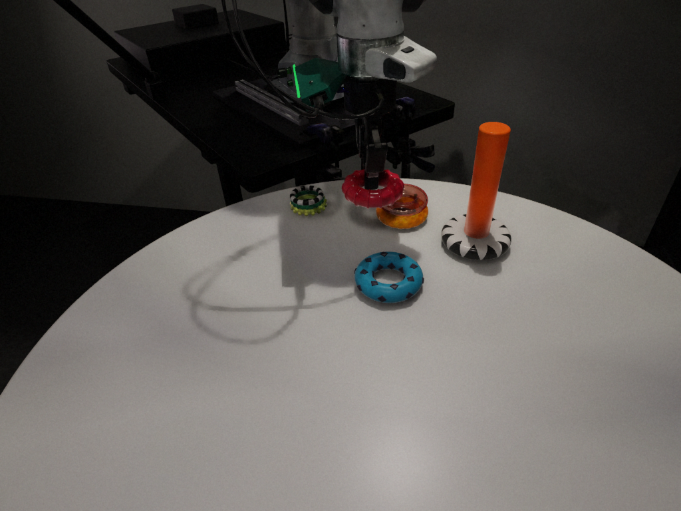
> From where this photo was taken, how far away is pixel (483,291)? Measure in centimeters.
Approximately 63.9 centimetres
> what depth is the ring stacking stand @ (459,232) at
Measure in centimeters.
Approximately 70.8 centimetres
> What's the length of the vector from the ring stacking stand @ (459,232) to the yellow-orange ring @ (394,221)? Measure in centimeters.
Approximately 10.7 centimetres
> Tell me the distance between the camera and pixel (345,342). Measure in centimeters.
Approximately 57.6 centimetres
> What's the range from the camera to the small striped ring @ (304,202)? Measure in centimeters.
Approximately 79.0 centimetres
> How far back from the lens is the clear ring @ (419,193)? Measure in centimeters.
Approximately 76.3 centimetres
> distance camera the red ring @ (357,190)
Measure in centimeters.
Approximately 67.9 centimetres
> Can you measure pixel (371,108) to the red ring @ (357,190)? Measure in centimeters.
Approximately 11.8 centimetres
